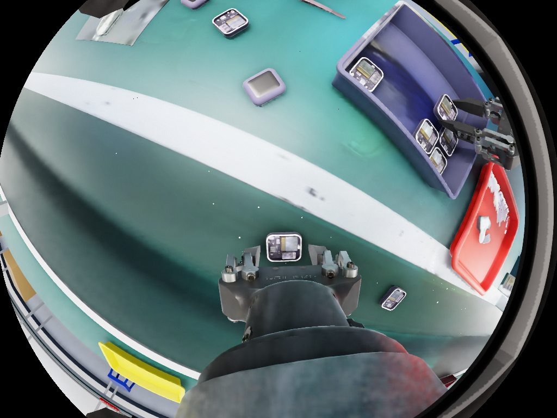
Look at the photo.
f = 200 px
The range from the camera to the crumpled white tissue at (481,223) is 0.24 meters.
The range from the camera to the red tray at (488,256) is 0.27 meters.
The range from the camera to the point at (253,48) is 0.19 meters.
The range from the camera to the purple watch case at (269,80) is 0.19 meters.
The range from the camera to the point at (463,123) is 0.15 meters.
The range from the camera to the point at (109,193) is 0.23 meters.
